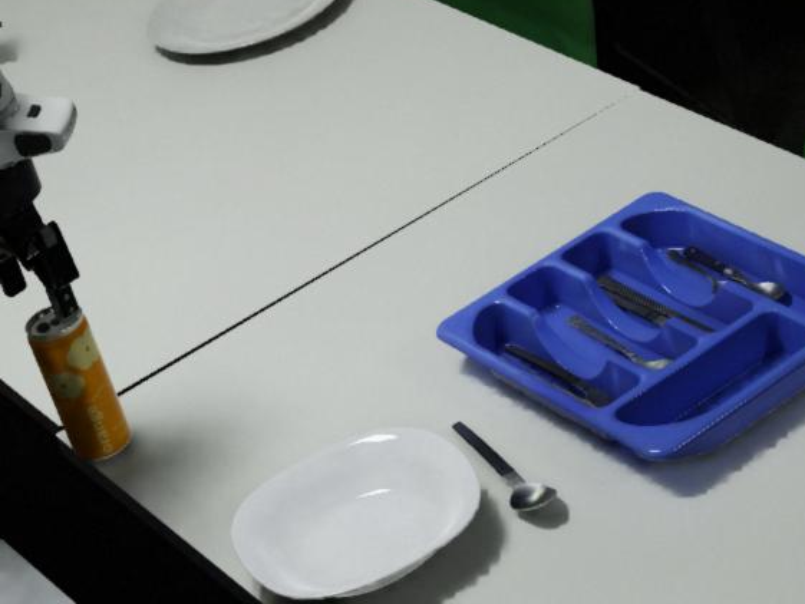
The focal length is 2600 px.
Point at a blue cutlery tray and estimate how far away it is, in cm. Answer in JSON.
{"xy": [795, 327], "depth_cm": 231.8}
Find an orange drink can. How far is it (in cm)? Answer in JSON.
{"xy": [91, 425], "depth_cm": 244.9}
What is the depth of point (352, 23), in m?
3.16
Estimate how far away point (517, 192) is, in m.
2.71
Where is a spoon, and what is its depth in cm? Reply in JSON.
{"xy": [525, 492], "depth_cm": 226.0}
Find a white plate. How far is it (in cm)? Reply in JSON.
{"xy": [360, 538], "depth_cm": 226.0}
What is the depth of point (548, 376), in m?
2.41
